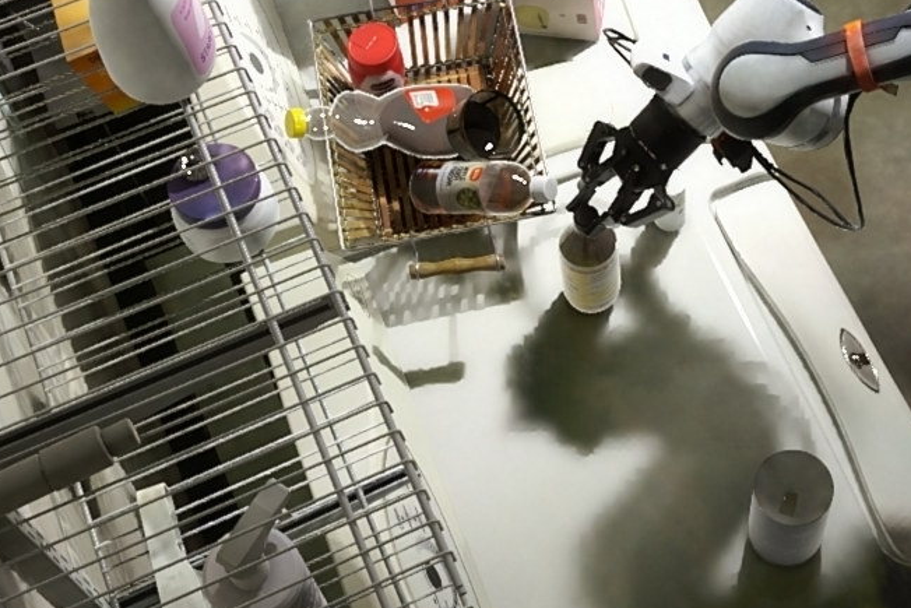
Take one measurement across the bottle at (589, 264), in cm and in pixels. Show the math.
True size ≈ 6.8 cm
Opposite edges: (560, 267), (618, 263)
Size in the image = sqrt((618 - 560)^2 + (267 - 263)^2) = 58 px
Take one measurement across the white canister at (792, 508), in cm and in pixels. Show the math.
True size ≈ 8.3 cm
Opposite edges: (751, 498), (828, 517)
Size in the image = sqrt((828 - 751)^2 + (517 - 498)^2) = 79 px
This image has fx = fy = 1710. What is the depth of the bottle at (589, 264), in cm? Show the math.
Depth = focal length * true size / size in the image = 1710 * 6.8 / 58 = 200.5 cm
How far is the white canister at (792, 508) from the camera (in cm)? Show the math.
Depth = focal length * true size / size in the image = 1710 * 8.3 / 79 = 179.7 cm
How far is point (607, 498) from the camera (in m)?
1.949
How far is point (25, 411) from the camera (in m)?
1.726
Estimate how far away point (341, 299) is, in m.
1.312
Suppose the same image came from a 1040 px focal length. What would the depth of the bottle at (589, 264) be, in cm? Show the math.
Depth = focal length * true size / size in the image = 1040 * 6.8 / 58 = 121.9 cm
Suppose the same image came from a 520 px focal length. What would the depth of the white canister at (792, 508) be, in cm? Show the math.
Depth = focal length * true size / size in the image = 520 * 8.3 / 79 = 54.6 cm
